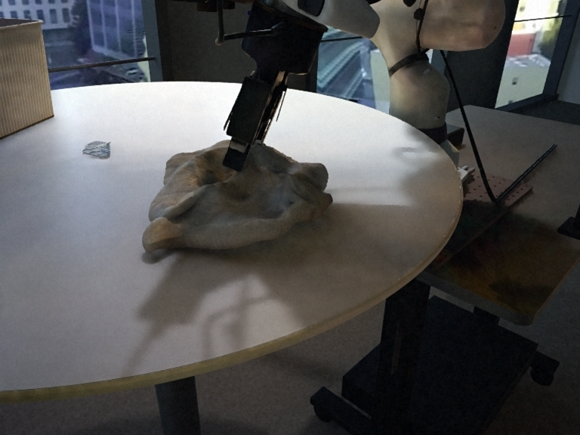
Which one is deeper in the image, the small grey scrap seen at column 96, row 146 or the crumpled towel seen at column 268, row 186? The small grey scrap, I'd say.
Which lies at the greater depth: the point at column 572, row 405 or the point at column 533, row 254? The point at column 572, row 405 is more distant.
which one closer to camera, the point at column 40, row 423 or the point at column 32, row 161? The point at column 32, row 161 is closer to the camera.
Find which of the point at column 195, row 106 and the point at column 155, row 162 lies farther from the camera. Looks like the point at column 195, row 106.
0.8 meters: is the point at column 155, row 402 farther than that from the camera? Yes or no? yes
